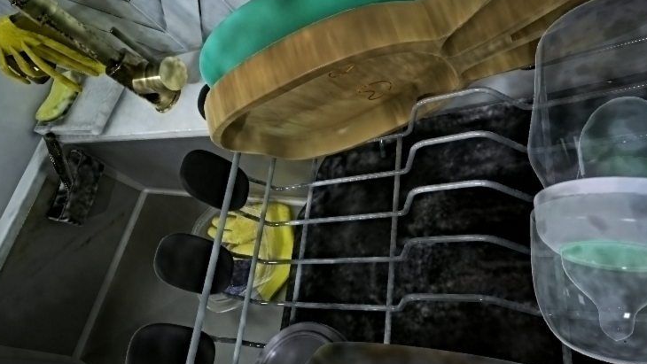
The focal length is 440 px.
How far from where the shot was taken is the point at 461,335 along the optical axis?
0.30 metres

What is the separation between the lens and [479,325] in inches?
11.56

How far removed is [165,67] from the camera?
551mm

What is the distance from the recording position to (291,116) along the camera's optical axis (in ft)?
0.96

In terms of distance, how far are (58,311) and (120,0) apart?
0.62m

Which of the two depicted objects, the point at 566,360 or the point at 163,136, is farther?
the point at 163,136

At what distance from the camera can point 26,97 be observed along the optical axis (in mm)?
850

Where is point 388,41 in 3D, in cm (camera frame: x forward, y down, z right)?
(19.1, -6.0, 2.7)

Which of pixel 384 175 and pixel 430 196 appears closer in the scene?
pixel 384 175

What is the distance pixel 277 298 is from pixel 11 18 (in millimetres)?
535

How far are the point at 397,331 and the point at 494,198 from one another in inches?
4.59

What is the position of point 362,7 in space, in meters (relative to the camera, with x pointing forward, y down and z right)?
(0.196, -0.076, 0.017)

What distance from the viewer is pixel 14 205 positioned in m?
0.81

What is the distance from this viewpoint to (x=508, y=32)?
218 millimetres

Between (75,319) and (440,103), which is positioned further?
(75,319)

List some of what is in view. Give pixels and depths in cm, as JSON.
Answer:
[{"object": "faucet handle", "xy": [167, 73], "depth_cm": 55.4}, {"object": "yellow rubber glove", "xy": [58, 50], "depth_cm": 60.7}, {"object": "drying rack", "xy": [219, 179], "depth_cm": 32.0}]

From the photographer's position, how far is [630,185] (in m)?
0.17

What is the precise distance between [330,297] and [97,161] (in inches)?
27.09
